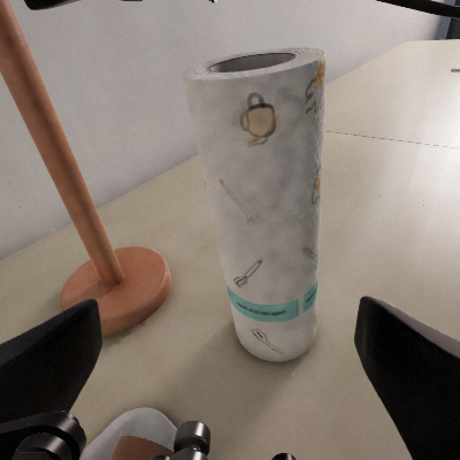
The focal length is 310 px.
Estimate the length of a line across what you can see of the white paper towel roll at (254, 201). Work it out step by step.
Physical size ≈ 24.4 cm
Edges: (254, 52), (254, 355)
Size in the image = 355 − 52 = 303 px
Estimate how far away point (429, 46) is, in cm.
141.5
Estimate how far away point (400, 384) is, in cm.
9.3
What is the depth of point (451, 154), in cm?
57.4
